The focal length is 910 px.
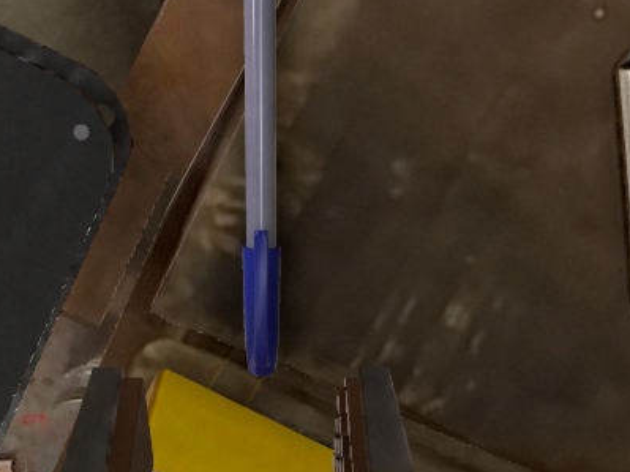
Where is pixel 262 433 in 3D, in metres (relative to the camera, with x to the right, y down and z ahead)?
(-0.015, 0.055, 0.255)

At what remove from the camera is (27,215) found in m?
0.717

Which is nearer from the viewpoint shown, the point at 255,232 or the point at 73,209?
the point at 255,232

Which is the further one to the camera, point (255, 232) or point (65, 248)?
point (65, 248)

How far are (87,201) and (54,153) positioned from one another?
0.045 m

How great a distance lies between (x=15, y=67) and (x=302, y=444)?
51.6cm

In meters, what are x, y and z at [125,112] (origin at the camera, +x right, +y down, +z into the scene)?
(-0.167, -0.108, 0.795)

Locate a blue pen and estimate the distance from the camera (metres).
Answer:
(259,87), 0.224 metres

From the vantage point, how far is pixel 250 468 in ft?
0.766

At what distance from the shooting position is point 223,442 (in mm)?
238

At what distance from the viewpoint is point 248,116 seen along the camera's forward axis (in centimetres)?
22.7

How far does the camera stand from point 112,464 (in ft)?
0.392

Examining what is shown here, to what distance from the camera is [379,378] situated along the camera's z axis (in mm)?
132

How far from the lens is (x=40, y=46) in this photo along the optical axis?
0.776 meters

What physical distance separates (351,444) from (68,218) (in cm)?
63.0

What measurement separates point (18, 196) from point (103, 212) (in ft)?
0.373

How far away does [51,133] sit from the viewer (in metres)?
0.701
